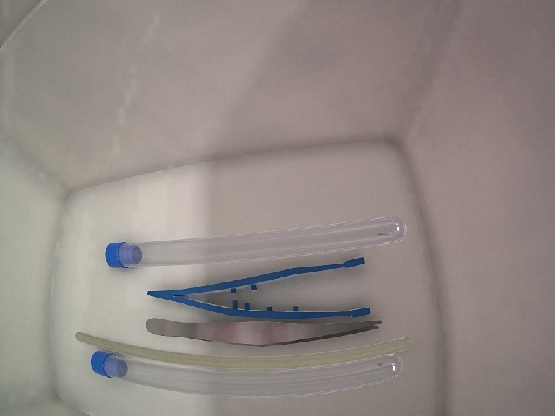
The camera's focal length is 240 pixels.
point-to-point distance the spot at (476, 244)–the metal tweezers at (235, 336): 10.9 centimetres
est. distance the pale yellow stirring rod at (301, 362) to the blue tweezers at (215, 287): 5.1 centimetres
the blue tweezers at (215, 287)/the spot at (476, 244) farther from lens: the blue tweezers at (215, 287)
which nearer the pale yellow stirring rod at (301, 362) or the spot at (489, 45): the spot at (489, 45)
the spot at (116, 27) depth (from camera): 6.2 centimetres
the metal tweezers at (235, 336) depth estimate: 9.7 centimetres
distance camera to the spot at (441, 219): 9.5 centimetres
